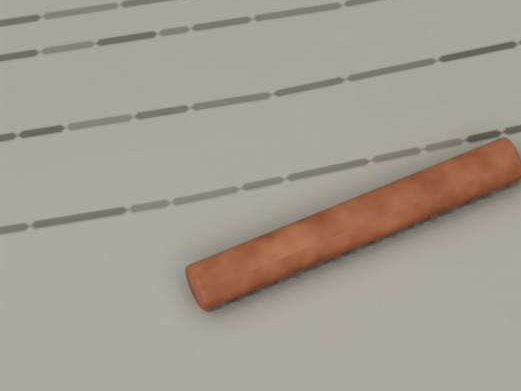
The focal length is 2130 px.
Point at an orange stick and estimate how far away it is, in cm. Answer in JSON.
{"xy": [301, 242], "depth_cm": 49.7}
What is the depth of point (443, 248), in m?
0.508
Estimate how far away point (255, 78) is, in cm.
53.9
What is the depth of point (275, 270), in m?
0.496
